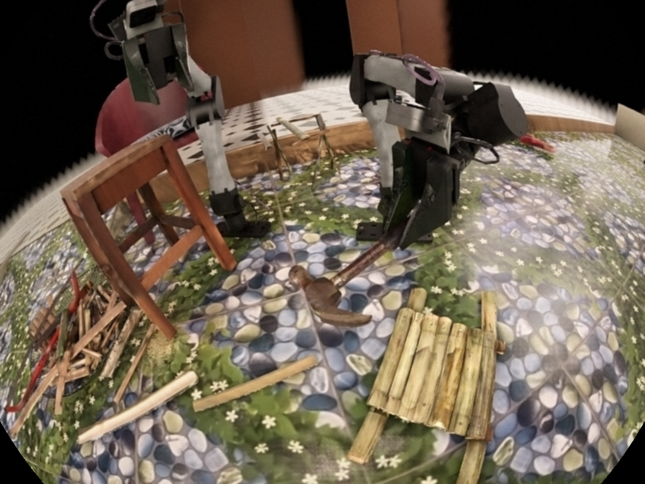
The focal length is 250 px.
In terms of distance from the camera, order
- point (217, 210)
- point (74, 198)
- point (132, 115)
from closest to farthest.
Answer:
point (74, 198) → point (217, 210) → point (132, 115)

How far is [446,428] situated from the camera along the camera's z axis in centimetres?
26.1

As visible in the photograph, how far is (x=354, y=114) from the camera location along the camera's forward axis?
131.5cm

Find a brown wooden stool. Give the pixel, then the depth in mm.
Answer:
(93, 203), 291 mm

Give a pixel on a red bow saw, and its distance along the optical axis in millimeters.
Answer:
[72, 309], 479 millimeters

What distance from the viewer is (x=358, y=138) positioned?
1151 millimetres

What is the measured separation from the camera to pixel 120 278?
14.08 inches

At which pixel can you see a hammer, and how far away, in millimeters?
(322, 305), 265 millimeters

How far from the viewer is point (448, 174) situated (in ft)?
0.785

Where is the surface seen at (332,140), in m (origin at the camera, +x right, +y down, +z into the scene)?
(0.049, -0.475, 1.130)

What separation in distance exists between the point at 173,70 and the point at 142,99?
0.292ft

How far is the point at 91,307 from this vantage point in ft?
1.650

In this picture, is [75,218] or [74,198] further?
[75,218]

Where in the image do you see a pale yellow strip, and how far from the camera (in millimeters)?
[283, 372], 389 millimeters

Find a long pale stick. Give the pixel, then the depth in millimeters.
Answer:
[134,409], 327 millimeters

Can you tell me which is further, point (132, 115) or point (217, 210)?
point (132, 115)

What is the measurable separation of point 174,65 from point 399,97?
1508 millimetres

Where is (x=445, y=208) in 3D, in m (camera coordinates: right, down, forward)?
(0.148, -0.041, 0.281)

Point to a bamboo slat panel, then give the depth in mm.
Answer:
(446, 368), 332 mm

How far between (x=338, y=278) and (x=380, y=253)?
0.063 meters

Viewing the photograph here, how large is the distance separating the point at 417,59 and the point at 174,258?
1.748ft

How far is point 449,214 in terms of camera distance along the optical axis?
29.6cm

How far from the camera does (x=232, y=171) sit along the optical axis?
1.080 m
